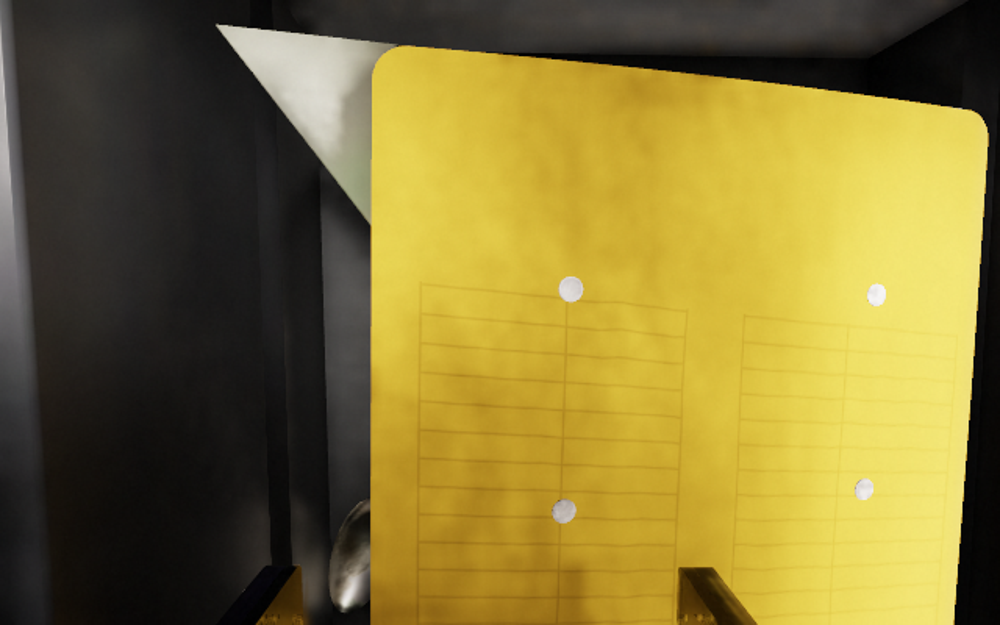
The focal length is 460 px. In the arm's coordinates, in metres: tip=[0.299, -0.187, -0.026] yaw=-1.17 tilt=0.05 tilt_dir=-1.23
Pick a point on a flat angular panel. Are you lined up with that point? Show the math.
Flat angular panel: pixel (313, 69)
Going straight down, the gripper lands at: (487, 500)
Error right in the image ≈ -0.052 m
Error up in the image ≈ 0.138 m
Image right, in the arm's axes = (cos(yaw), sin(yaw)) = (cos(-1.17), sin(-1.17)) = (0.390, -0.921)
Image up, in the arm's axes = (-sin(yaw), cos(yaw)) = (0.921, 0.390)
Move = error right × image right + error up × image up = -0.052 × (0.390, -0.921) + 0.138 × (0.921, 0.390) = (0.107, 0.102) m
New position = tip + move = (0.299, -0.187) + (0.107, 0.102) = (0.406, -0.085) m
Length of the move = √(0.107² + 0.102²) = 0.148 m
Lined up (within 0.02 m)? 0.148 ≥ 0.02, so no
